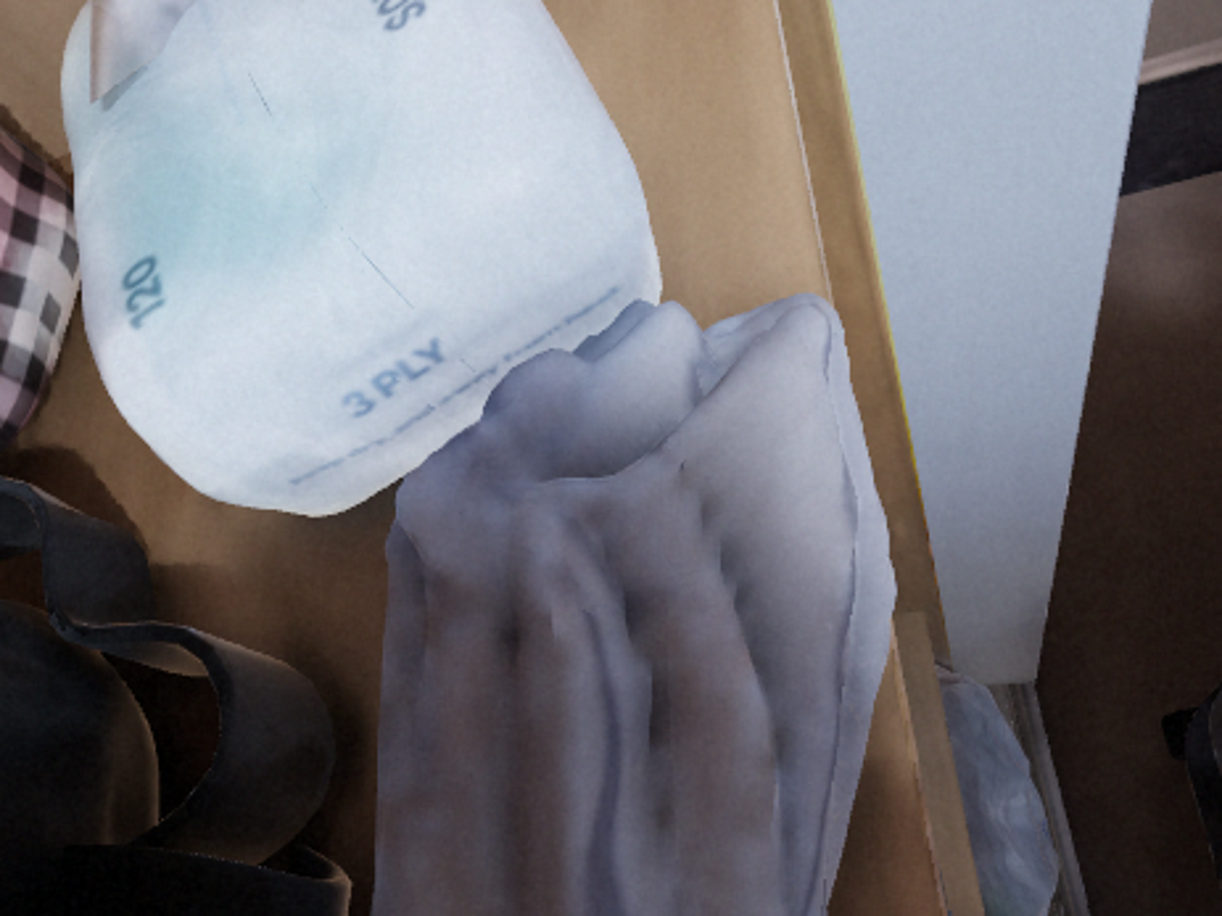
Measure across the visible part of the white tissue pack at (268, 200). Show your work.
True size ≈ 10.4 cm
Edges: (84, 311), (556, 28)
Size in the image = sqrt((556 - 84)^2 + (311 - 28)^2) = 550 px
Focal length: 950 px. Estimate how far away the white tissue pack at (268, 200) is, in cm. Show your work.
Distance = focal length * true size / size in the image = 950 * 10.4 / 550 = 18.0 cm
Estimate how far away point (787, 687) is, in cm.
13.0
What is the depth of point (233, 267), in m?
0.172
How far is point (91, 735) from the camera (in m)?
0.185
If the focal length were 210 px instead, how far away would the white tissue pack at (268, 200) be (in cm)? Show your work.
Distance = focal length * true size / size in the image = 210 * 10.4 / 550 = 4.0 cm
